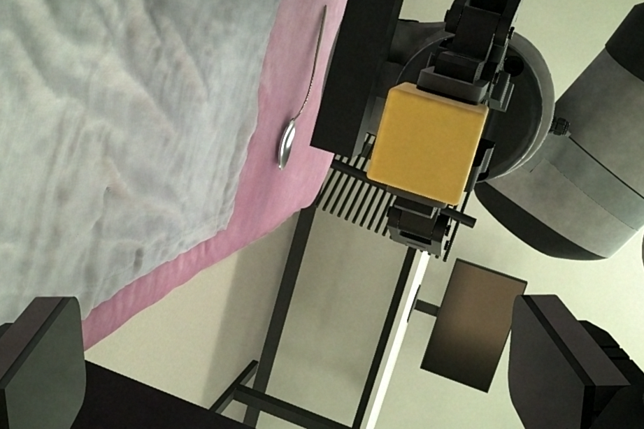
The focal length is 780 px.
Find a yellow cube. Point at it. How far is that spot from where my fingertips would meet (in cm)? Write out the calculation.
Where the fingertips would meet: pixel (297, 332), depth ~ 15.3 cm
Yellow cube: pixel (427, 132), depth ~ 25.3 cm
Ahead = object depth - fingertip depth = 25.3 - 15.3 = 10.0 cm
Right of the fingertips ~ 4.0 cm
Down from the fingertips ~ -4.8 cm
Distance = sqrt(ahead**2 + right**2 + down**2) = sqrt(10.0**2 + 4.0**2 + (-4.8)**2) = 11.8 cm
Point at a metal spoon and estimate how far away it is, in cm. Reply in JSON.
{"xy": [286, 152], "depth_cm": 77.3}
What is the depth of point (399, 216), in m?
0.324
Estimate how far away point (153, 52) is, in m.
0.440
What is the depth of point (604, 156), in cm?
46.9
